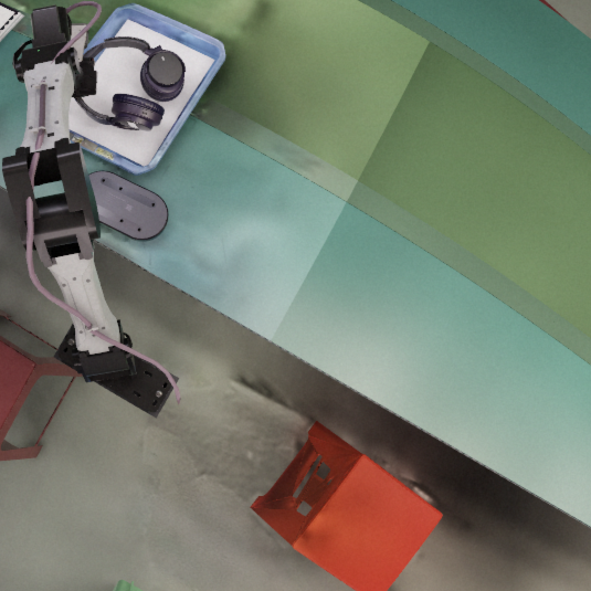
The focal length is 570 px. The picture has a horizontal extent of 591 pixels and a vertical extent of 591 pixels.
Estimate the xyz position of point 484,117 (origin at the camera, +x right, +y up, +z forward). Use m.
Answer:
(0.417, 0.383, 1.156)

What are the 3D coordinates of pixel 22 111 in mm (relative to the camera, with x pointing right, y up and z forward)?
(-516, 364, 969)

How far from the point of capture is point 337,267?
1038mm

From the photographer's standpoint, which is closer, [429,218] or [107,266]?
[429,218]

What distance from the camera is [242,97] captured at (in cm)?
105.5

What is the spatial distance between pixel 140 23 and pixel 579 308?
3.573 ft

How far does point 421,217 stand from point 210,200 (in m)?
0.406

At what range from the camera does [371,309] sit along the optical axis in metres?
1.039

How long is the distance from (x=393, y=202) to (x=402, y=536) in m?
0.782

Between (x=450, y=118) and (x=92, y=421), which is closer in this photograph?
(x=450, y=118)

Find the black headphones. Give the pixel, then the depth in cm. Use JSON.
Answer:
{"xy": [170, 80], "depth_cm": 95.4}

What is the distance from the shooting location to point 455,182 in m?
1.115

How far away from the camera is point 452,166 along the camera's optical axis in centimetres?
112.0

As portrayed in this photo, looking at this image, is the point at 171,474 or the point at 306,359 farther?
the point at 171,474

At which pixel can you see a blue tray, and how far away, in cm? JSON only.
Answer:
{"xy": [148, 16], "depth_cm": 101.3}

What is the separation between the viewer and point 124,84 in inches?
39.76

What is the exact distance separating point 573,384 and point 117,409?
125.5 cm

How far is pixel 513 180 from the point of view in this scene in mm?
1145

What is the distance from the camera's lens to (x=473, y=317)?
3.534 ft
